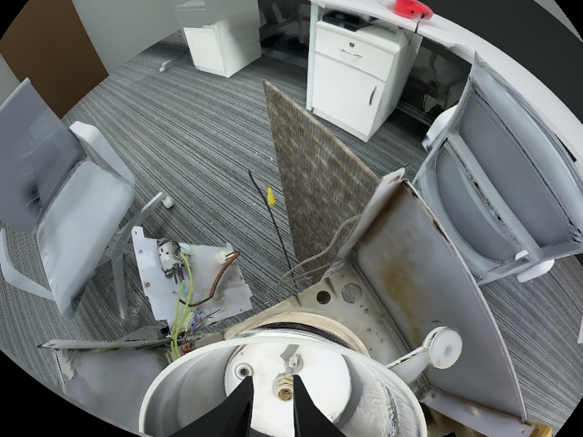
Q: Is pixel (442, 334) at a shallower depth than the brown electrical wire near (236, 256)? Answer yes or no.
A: Yes
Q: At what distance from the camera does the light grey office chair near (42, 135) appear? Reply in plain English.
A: 18.8 inches, roughly.
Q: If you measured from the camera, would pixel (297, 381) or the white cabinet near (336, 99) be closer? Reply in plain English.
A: It's pixel (297, 381).
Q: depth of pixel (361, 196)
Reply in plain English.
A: 9.4 inches, roughly.
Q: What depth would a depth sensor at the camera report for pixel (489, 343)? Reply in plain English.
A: Approximately 4.5 inches.
